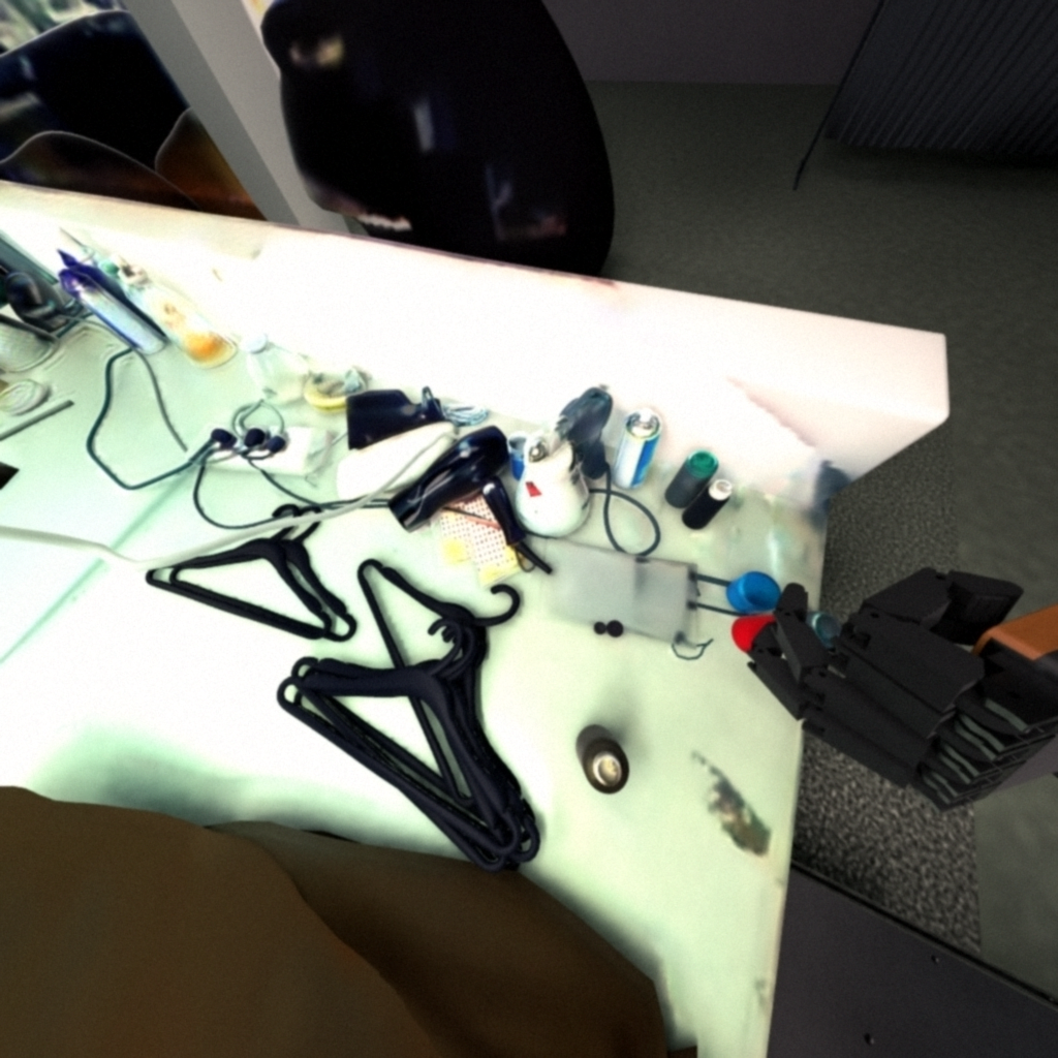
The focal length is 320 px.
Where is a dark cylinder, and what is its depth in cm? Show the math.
Pixel: (690, 488)
Endpoints: (670, 505), (710, 452)
Apparent span = sqrt((710 - 670)**2 + (505 - 452)**2) = 66 px
Physical span ~ 9.9 cm
Depth = focal length * physical span / apparent span = 320 * 9.9 / 66 = 48.0 cm
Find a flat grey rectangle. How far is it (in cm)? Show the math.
Pixel: (629, 593)
Endpoints: (542, 578), (697, 607)
Apparent span = sqrt((697 - 542)**2 + (607 - 578)**2) = 158 px
Physical span ~ 22.0 cm
Depth = focal length * physical span / apparent span = 320 * 22.0 / 158 = 44.6 cm
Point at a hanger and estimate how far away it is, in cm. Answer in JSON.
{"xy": [293, 546], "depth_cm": 54.4}
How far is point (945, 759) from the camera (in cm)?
17.4
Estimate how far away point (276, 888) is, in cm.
32.8
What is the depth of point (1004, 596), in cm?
17.7
